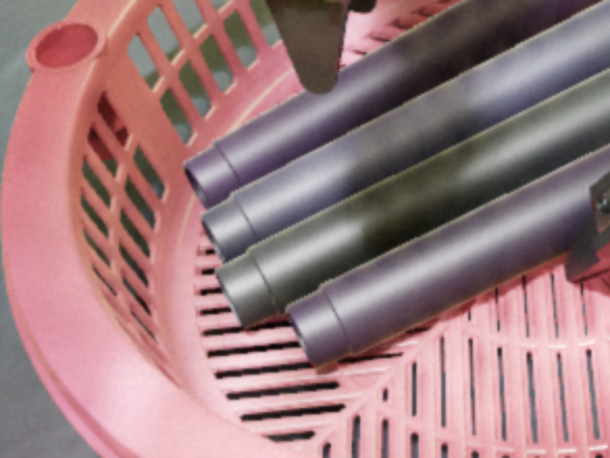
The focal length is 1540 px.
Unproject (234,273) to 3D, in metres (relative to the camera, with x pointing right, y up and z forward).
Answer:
(-0.021, -0.013, 0.449)

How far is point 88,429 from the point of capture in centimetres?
38.2

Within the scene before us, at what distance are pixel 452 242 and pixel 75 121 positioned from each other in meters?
0.115

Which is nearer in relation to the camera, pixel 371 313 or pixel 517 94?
pixel 371 313

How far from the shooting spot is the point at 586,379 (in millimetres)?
423

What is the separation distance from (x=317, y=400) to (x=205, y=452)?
0.282ft

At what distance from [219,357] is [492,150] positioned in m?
0.101

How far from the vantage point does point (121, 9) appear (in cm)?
47.9

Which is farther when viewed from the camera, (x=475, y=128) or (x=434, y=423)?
(x=475, y=128)

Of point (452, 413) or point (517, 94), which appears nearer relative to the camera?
point (452, 413)

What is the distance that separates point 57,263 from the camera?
410 mm

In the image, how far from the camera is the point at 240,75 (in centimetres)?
52.3

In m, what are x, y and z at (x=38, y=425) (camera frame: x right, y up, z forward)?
(-0.080, -0.059, 0.466)

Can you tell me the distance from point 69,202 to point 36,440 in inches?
3.15

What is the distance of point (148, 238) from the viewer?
0.478 m

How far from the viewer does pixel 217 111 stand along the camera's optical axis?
518mm

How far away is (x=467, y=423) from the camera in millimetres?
422

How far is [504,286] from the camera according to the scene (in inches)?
17.72

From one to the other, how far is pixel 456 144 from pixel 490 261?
0.046 m

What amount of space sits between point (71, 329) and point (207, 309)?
0.094 meters

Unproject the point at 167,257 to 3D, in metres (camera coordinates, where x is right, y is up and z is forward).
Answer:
(-0.043, -0.009, 0.485)
